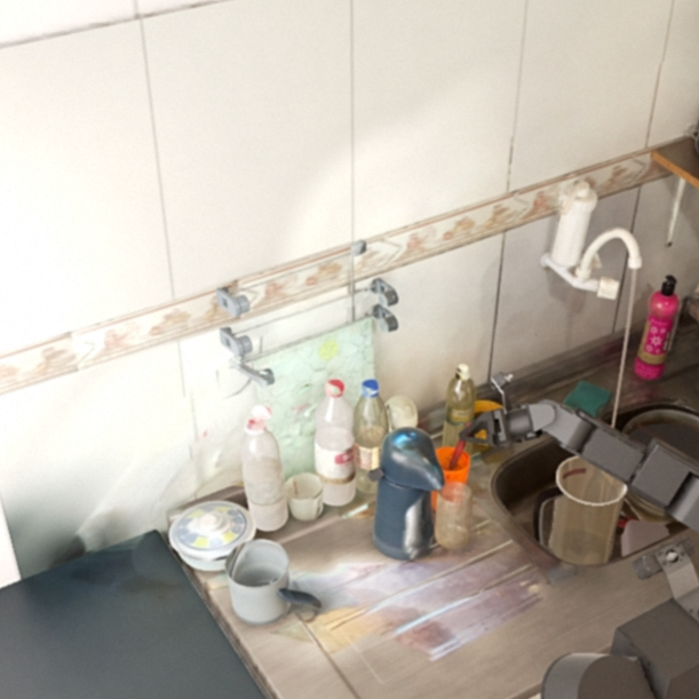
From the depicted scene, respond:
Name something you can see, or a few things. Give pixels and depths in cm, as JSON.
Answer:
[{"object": "grey metal container", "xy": [269, 603], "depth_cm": 202.9}, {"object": "dark blue thermos", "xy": [410, 466], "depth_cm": 206.4}, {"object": "metal dish rack", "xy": [693, 295], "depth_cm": 256.8}, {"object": "clear bottle", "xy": [338, 454], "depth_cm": 222.8}, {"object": "small off-white cup", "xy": [303, 493], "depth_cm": 231.4}]

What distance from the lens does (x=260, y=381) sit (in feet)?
6.94

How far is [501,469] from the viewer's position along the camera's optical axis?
2.42 m

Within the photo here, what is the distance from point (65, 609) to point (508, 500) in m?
0.96

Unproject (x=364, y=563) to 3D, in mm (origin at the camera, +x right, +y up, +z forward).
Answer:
(28, -406, 2194)

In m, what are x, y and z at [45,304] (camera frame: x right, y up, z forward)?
(-0.482, 0.071, 1.838)

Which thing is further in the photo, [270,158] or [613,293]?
[613,293]

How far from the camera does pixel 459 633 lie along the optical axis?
2.06m

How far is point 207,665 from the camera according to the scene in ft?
6.50

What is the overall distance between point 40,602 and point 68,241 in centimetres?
69.9

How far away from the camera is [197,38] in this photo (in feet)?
5.69

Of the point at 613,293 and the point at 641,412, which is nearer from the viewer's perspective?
the point at 613,293

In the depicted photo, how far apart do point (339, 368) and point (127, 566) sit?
0.55 m

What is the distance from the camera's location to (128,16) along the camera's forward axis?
1671mm

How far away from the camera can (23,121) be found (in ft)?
5.44

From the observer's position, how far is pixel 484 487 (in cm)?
237.3

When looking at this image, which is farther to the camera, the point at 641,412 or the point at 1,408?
the point at 641,412

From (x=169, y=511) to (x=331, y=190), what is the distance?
0.70 meters
